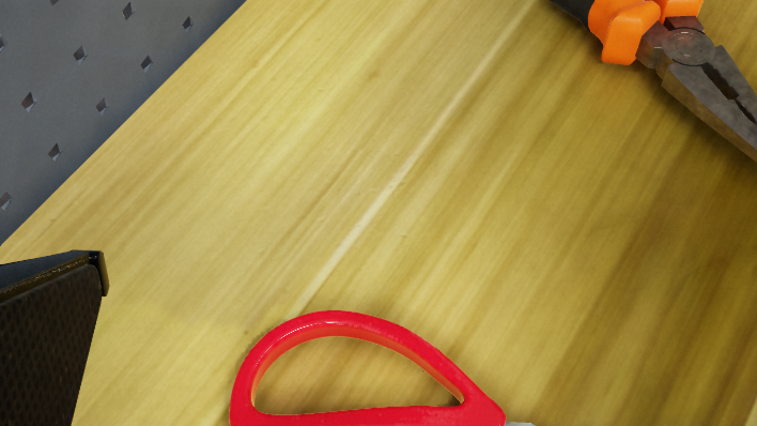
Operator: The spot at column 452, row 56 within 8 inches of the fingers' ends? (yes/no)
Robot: no
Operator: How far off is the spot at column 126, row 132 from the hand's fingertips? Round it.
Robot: ~10 inches
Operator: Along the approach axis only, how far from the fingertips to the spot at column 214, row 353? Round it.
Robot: ~5 inches
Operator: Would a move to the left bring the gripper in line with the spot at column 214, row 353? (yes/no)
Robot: yes
